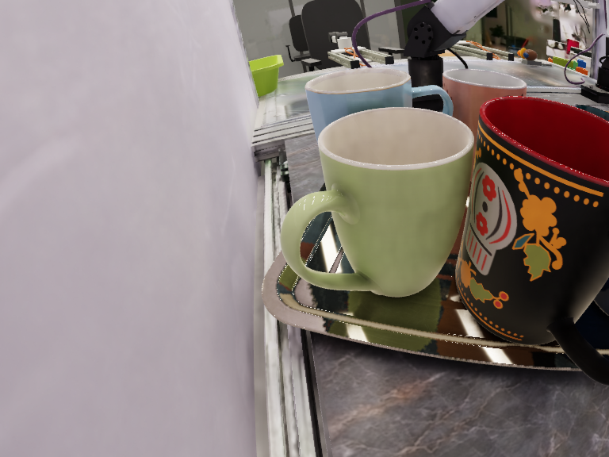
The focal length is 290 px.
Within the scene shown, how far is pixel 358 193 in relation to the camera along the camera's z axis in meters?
0.13

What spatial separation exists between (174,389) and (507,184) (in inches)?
6.53

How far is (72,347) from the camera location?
60 mm

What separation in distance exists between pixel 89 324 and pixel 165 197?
86 millimetres

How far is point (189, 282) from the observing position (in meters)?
0.15

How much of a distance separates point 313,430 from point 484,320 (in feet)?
0.41

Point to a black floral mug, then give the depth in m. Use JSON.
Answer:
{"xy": [549, 178], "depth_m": 0.080}

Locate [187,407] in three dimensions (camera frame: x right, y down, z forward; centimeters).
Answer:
(-5.3, 8.2, 10.9)

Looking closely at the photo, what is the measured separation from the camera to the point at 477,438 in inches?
4.08

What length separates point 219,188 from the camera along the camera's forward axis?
24.5 centimetres

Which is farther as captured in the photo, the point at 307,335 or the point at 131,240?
the point at 307,335

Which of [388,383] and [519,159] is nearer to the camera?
[519,159]

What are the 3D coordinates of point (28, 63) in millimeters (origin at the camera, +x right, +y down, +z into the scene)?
(-85, -51, 51)

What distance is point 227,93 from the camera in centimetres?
35.2

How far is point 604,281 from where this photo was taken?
9.0 centimetres

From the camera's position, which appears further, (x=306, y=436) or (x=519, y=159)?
(x=306, y=436)

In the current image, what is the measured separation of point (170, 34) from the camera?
6.77 inches

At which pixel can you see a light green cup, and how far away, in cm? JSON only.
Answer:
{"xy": [371, 162], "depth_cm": 19.2}

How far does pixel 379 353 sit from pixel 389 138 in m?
0.14
